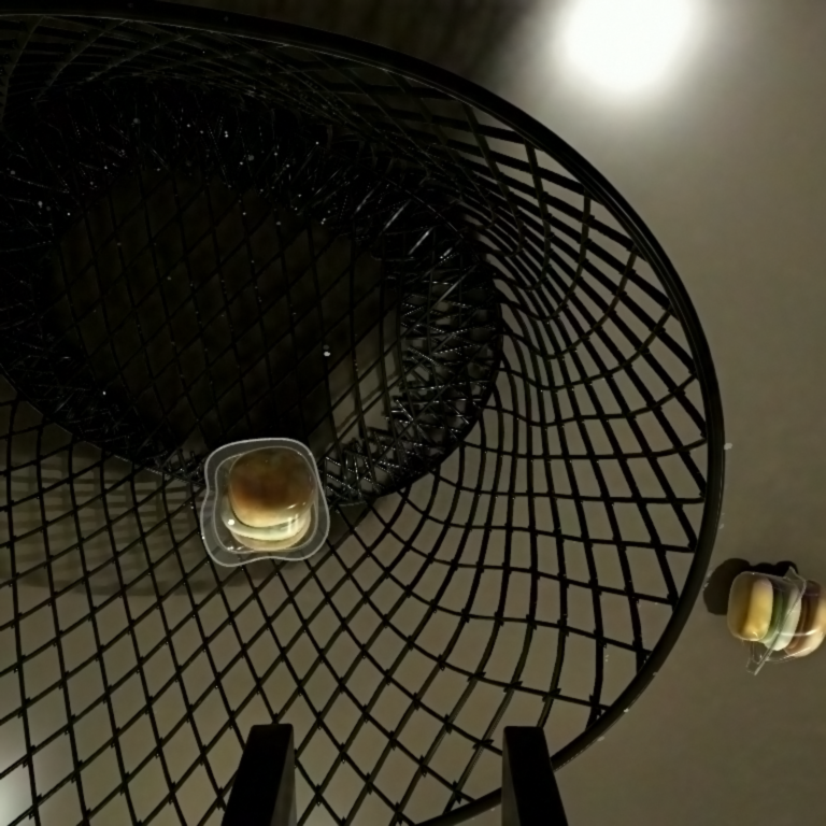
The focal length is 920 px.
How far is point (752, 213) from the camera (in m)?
0.257
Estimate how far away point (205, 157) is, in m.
0.241
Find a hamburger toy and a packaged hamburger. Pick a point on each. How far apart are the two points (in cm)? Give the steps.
Hamburger toy: at (292, 514), depth ≈ 25.0 cm
Packaged hamburger: at (772, 621), depth ≈ 29.2 cm
Difference in the image plane ≈ 15.2 cm
Depth difference = 29.2 - 25.0 = 4.2 cm
Total distance = sqrt(difference in the image plane^2 + depth difference^2) = sqrt(15.2^2 + 4.2^2) = 15.8 cm
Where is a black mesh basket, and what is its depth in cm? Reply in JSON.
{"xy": [126, 61], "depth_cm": 17.7}
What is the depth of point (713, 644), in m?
0.326
